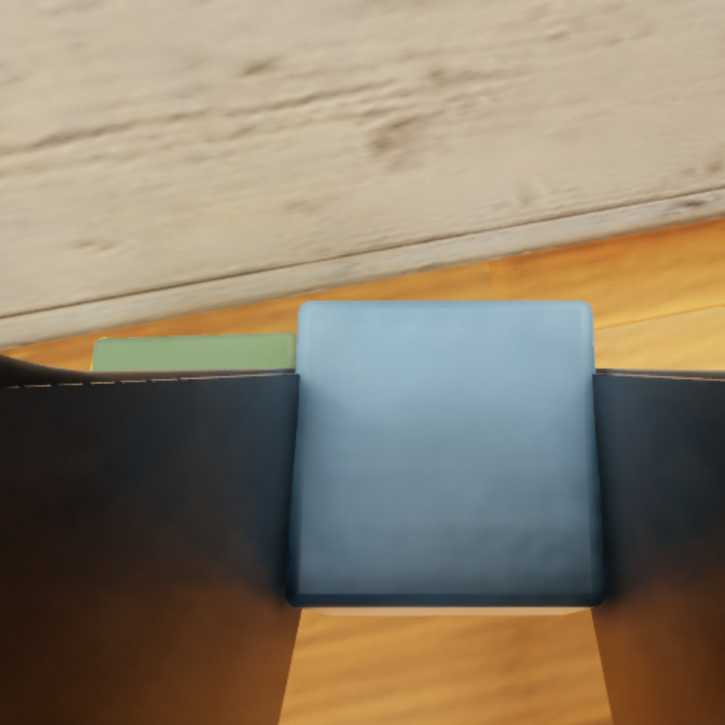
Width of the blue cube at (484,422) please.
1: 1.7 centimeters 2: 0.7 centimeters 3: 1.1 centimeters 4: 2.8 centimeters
4

